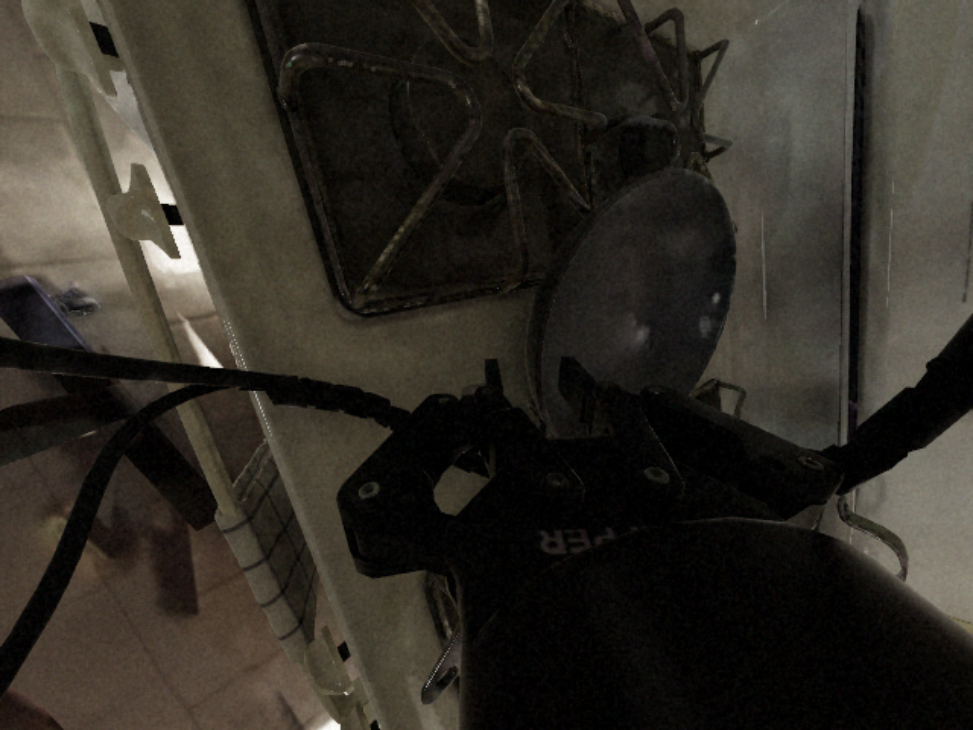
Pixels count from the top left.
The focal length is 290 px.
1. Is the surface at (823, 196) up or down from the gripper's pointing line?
up
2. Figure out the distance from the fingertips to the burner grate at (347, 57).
17.1 cm
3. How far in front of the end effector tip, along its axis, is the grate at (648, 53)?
15.9 cm
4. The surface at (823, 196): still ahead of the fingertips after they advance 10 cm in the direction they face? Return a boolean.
true
